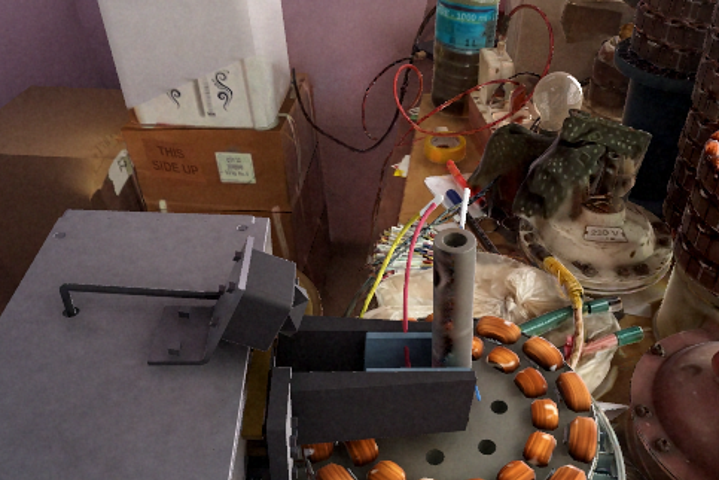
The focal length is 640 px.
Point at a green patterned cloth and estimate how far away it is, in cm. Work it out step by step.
Pixel: (569, 172)
Edge pixels: (528, 221), (586, 112)
Apparent size = √((586 - 528)² + (221 - 112)²) = 123 px
Physical size ≈ 11.5 cm
Distance = focal length × physical size / apparent size = 640 × 11.5 / 123 = 59.8 cm
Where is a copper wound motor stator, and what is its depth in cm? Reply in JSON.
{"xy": [547, 473], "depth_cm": 24.4}
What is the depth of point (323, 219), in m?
1.758
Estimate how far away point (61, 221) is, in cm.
25.7
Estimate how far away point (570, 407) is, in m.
0.267
